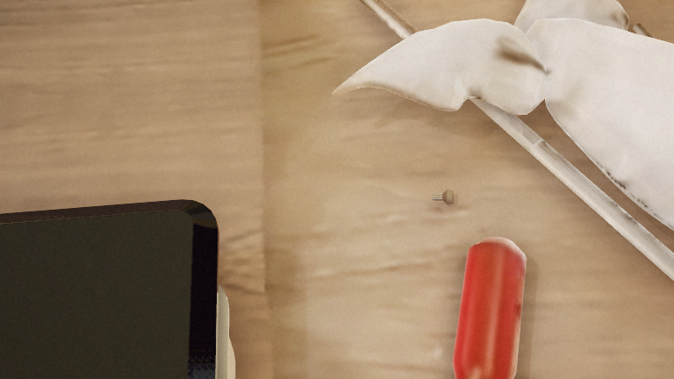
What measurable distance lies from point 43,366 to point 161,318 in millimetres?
26

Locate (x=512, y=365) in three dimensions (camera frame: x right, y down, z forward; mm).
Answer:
(41, 42, 173)

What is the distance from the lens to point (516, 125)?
8.16 inches

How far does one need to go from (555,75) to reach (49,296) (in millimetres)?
144

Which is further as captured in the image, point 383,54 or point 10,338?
point 383,54

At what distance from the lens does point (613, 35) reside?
20.4 centimetres

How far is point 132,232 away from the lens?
0.169 meters

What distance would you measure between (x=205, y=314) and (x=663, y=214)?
116mm

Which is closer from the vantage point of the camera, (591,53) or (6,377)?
(6,377)

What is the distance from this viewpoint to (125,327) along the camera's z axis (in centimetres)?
15.8

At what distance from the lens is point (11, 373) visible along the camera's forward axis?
0.154m

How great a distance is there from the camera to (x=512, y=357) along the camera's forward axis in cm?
17.4

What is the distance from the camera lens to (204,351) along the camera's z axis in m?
0.157

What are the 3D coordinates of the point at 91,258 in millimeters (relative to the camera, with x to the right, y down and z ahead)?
(-56, 16, 166)

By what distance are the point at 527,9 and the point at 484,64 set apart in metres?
0.039

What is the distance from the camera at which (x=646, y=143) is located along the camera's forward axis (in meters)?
0.185

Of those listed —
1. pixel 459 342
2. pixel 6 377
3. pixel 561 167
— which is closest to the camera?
pixel 6 377
